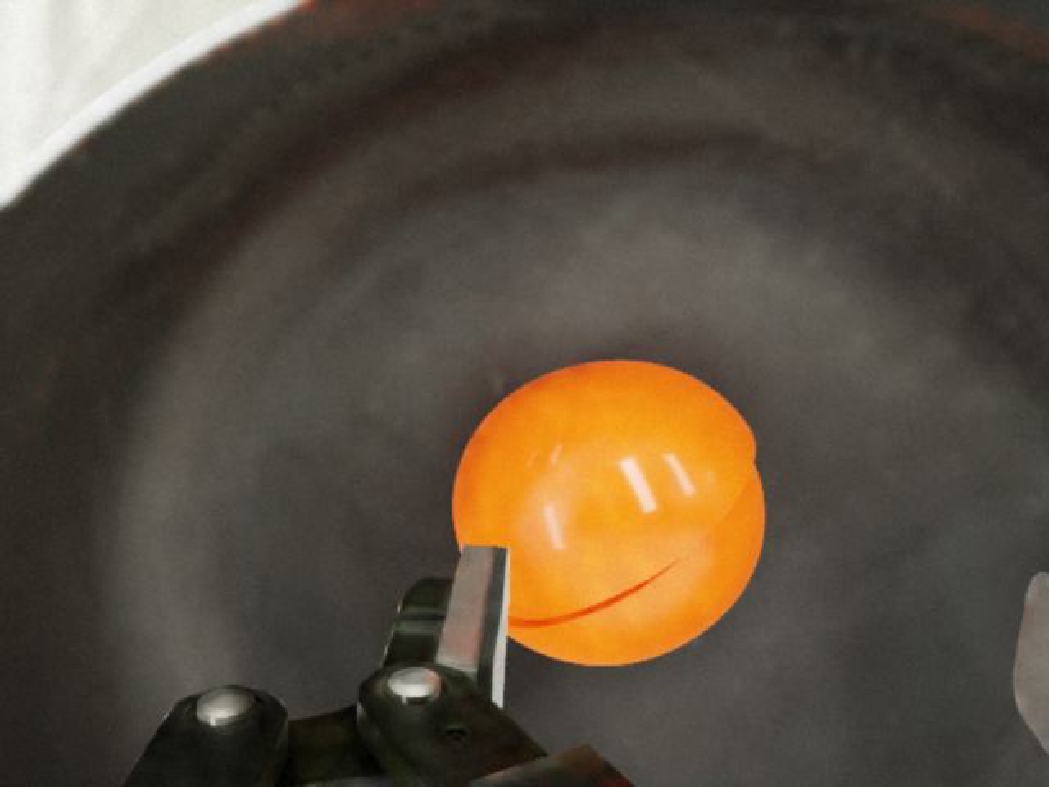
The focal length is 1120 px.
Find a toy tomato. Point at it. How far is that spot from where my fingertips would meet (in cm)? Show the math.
Where the fingertips would meet: pixel (753, 592), depth ≈ 16.9 cm
Toy tomato: pixel (626, 476), depth ≈ 18.2 cm
Forward = object depth - fingertip depth = 18.2 - 16.9 = 1.3 cm
Right of the fingertips ≈ -1.8 cm
Down from the fingertips ≈ -1.7 cm
Total distance = √(forward² + right² + down²) = √(1.3² + (-1.8)² + (-1.7)²) = 2.8 cm
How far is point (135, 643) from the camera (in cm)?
23.7
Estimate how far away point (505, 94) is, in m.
0.206
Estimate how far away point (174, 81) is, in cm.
12.2
